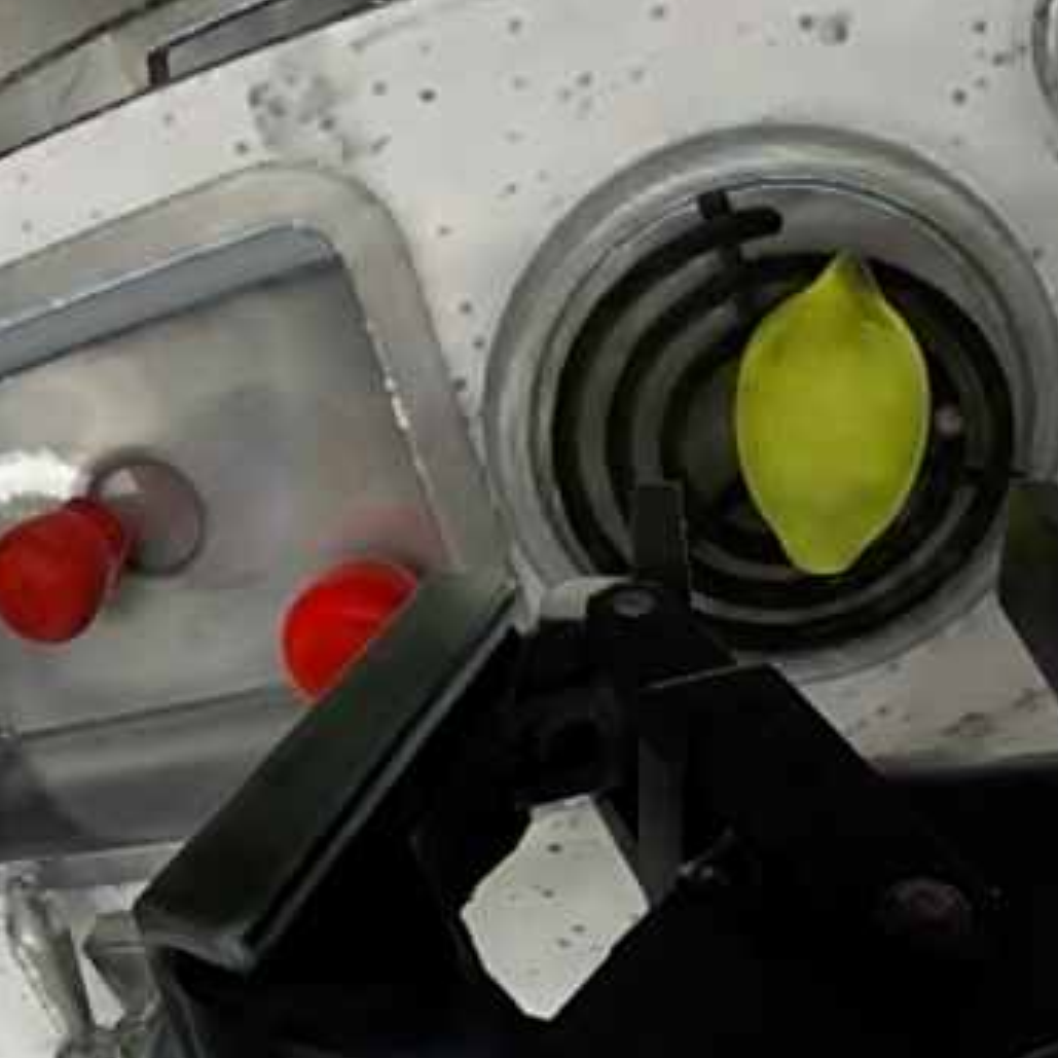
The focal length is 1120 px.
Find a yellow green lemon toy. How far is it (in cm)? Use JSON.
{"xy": [797, 371], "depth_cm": 20.0}
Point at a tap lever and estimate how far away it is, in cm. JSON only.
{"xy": [35, 954], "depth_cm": 29.1}
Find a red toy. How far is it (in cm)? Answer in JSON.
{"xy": [63, 553], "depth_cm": 30.7}
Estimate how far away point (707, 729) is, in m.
0.095
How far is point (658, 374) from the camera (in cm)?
24.3
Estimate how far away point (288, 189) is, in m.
0.235
